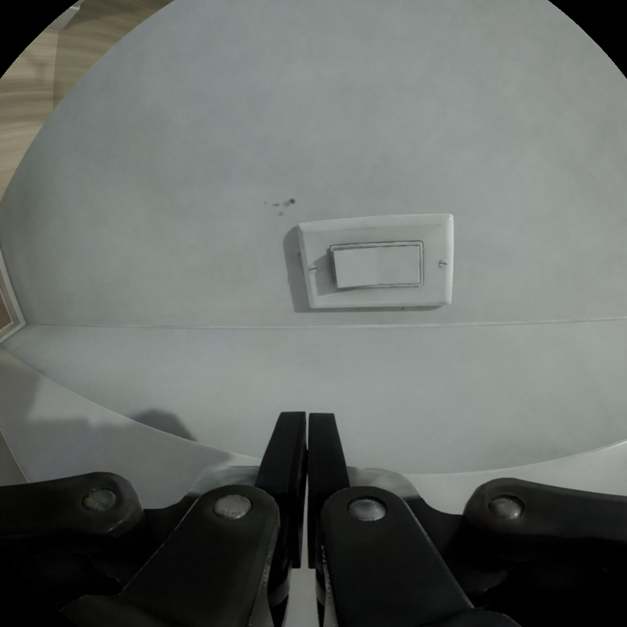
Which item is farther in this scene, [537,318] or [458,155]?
[537,318]

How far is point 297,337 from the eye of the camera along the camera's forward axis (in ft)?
0.735

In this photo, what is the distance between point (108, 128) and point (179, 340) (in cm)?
25.5

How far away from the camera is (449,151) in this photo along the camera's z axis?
144 millimetres

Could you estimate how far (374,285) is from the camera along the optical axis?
19.4 cm

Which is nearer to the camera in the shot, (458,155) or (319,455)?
(319,455)

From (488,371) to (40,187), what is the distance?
24.66 inches

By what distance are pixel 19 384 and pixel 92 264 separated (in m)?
0.189

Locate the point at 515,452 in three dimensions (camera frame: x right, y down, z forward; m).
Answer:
(0.097, 0.067, 0.092)

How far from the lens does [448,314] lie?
0.650 feet

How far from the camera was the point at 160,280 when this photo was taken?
0.839ft

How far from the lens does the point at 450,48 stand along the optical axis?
4.07 inches

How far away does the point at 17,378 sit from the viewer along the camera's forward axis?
18.7 cm

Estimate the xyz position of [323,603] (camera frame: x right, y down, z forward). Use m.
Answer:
(0.002, 0.045, 0.024)

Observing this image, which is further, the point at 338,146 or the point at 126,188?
the point at 126,188

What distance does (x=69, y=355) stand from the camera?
0.848 ft

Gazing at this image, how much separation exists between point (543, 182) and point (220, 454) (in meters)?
0.266
